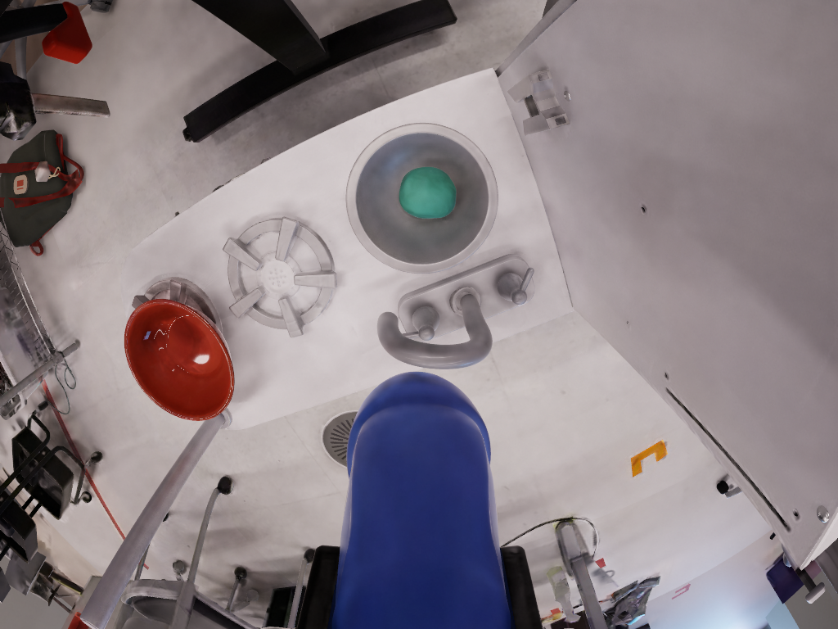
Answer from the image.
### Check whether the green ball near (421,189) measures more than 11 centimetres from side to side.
No

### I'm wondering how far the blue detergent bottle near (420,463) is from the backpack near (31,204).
Roughly 131.8 centimetres in a straight line.

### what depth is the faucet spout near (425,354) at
28.6 centimetres, roughly.

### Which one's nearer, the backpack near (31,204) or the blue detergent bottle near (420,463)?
the blue detergent bottle

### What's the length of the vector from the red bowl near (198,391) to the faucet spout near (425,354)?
It comes to 33.4 centimetres.

